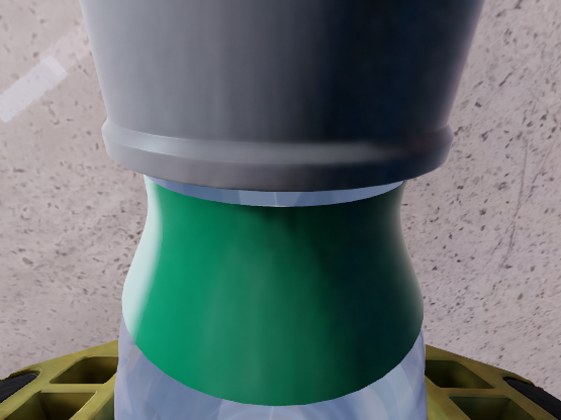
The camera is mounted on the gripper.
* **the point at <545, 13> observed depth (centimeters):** 11.2
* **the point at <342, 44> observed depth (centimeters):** 1.6
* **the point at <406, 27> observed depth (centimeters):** 1.7
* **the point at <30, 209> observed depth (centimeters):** 11.4
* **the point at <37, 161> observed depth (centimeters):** 10.8
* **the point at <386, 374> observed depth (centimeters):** 2.9
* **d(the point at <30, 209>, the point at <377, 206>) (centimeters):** 14.7
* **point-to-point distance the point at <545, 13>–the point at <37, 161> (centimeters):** 20.7
